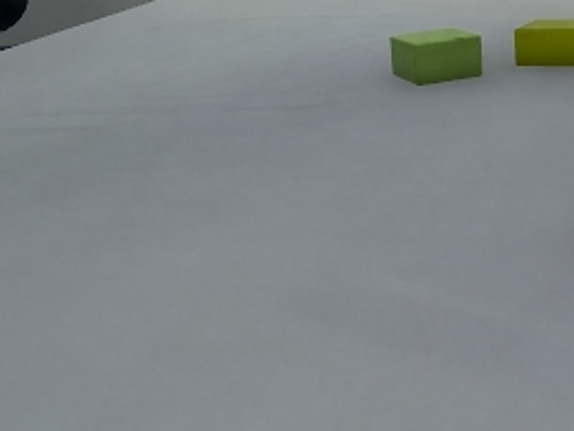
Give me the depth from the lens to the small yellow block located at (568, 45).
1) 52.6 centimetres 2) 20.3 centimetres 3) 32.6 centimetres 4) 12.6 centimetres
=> 3) 32.6 centimetres
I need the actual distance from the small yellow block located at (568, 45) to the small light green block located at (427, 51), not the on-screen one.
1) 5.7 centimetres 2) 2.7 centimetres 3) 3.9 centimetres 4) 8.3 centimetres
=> 1) 5.7 centimetres
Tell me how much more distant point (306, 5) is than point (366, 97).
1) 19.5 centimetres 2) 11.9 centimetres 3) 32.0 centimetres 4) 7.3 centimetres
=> 3) 32.0 centimetres
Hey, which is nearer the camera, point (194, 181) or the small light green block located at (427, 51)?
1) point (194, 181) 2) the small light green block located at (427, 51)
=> 1) point (194, 181)
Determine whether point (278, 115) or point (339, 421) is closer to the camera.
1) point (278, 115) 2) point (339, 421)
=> 2) point (339, 421)
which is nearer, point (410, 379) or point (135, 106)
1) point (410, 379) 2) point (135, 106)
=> 1) point (410, 379)
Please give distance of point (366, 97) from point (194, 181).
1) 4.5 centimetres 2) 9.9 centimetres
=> 2) 9.9 centimetres
